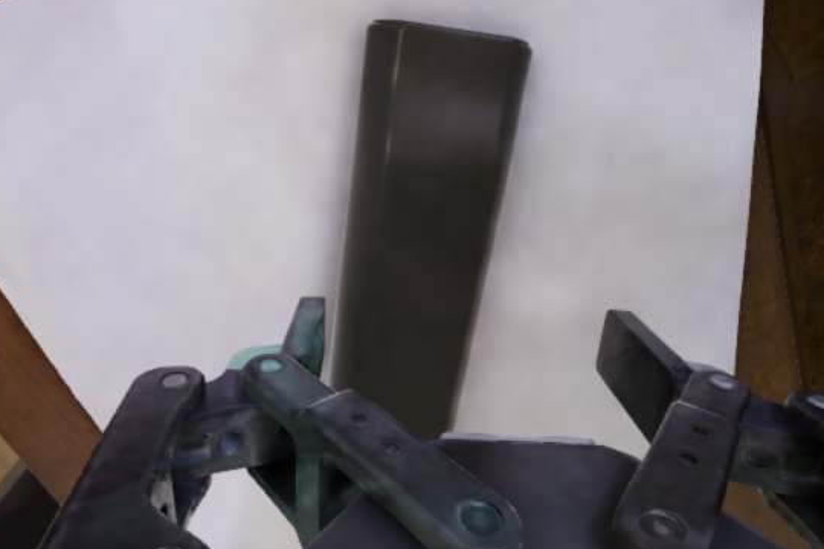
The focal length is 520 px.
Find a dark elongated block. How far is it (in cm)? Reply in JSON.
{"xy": [411, 260], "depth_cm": 17.4}
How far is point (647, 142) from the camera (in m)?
0.19
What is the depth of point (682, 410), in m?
0.10
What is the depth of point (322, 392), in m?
0.10
